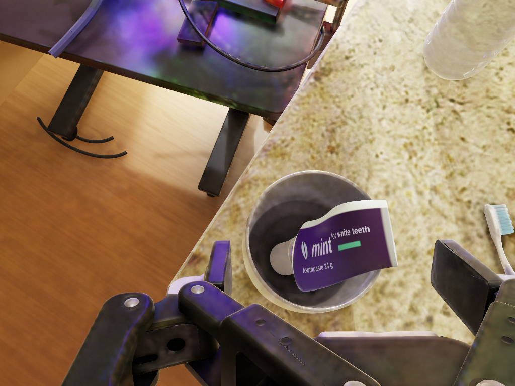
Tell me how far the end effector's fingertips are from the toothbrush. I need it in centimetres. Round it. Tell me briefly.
Straight-line range from the fingertips to the toothbrush: 22 cm.
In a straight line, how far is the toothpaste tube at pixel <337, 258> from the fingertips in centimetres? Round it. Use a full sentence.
The Euclidean distance from the gripper fingertips to the toothpaste tube at pixel <337, 258> is 5 cm.
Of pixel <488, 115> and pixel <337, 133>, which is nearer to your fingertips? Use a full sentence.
Considering pixel <488, 115> and pixel <337, 133>, the one nearest the gripper tips turns out to be pixel <337, 133>.
